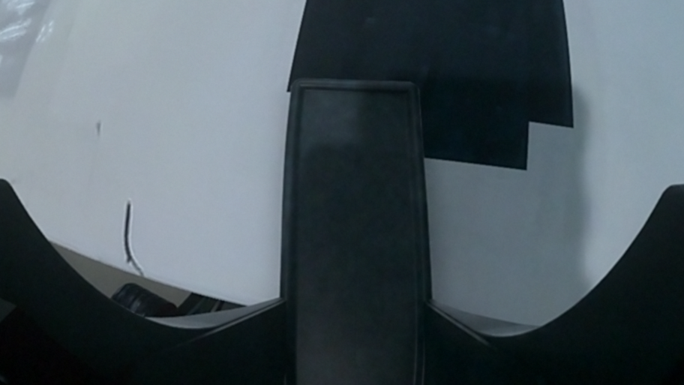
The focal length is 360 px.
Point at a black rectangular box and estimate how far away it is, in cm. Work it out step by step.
Location: (328, 177)
Edges: (280, 253), (431, 257)
Span in the image = √((431 − 280)² + (257 − 253)²) = 151 px
Real span ≈ 5.0 cm
Distance = focal length × real span / span in the image = 360 × 5.0 / 151 = 11.9 cm
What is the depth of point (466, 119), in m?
0.164
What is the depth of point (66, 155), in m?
0.154
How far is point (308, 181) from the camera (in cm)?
12.2
